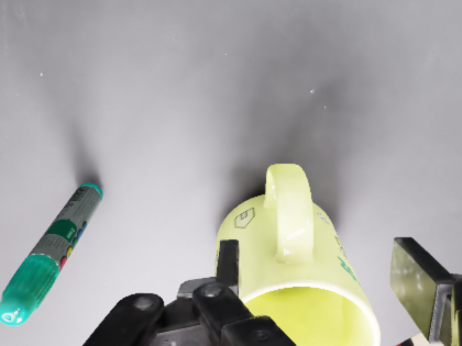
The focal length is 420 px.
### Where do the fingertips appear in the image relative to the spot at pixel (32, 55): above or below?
below

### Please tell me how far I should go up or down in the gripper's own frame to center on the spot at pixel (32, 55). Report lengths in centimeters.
7.8 centimetres up

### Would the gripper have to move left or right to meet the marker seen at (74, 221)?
left

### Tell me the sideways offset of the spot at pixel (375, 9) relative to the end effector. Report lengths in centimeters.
4.6 centimetres right

